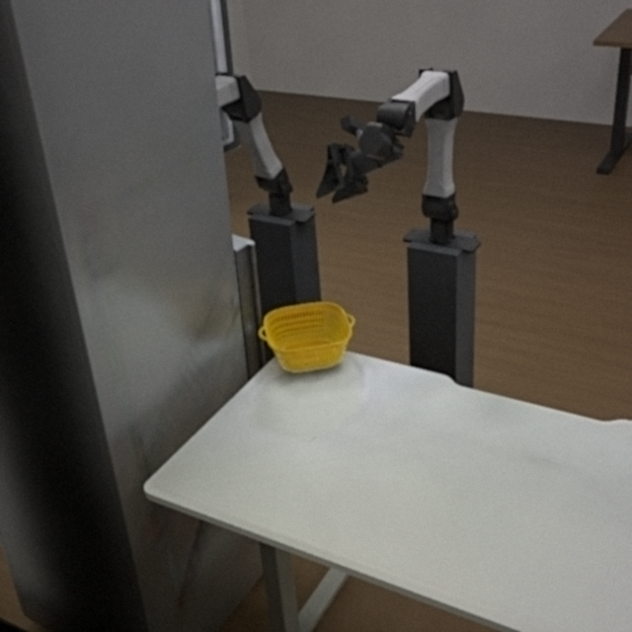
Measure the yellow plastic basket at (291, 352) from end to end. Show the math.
True size ≈ 19.5 cm
Endpoints: (268, 343), (351, 329)
Size in the image = √((351 - 268)² + (343 - 329)²) = 84 px
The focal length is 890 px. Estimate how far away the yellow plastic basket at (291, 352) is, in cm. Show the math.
Distance = focal length × true size / size in the image = 890 × 19.5 / 84 = 206.6 cm
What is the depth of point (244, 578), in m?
2.44
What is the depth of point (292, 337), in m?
2.19
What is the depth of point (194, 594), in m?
2.22
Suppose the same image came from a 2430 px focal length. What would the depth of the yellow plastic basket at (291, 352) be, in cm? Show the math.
Distance = focal length × true size / size in the image = 2430 × 19.5 / 84 = 564.1 cm
